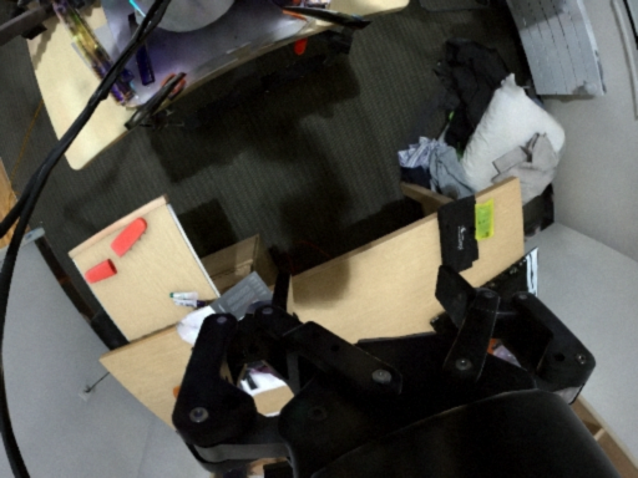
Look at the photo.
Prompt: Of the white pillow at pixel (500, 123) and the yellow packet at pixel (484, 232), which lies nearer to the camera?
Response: the yellow packet

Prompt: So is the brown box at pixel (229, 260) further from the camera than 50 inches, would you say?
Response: nope

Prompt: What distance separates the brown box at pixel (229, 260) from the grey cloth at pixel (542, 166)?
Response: 52.3 inches

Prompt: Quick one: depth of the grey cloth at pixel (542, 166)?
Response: 34.4 inches

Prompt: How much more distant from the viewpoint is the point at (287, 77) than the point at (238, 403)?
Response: 37.4 inches

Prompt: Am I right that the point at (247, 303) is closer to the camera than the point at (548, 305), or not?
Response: yep

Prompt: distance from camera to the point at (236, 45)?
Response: 13.4 inches

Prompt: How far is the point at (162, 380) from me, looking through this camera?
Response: 24.5 inches

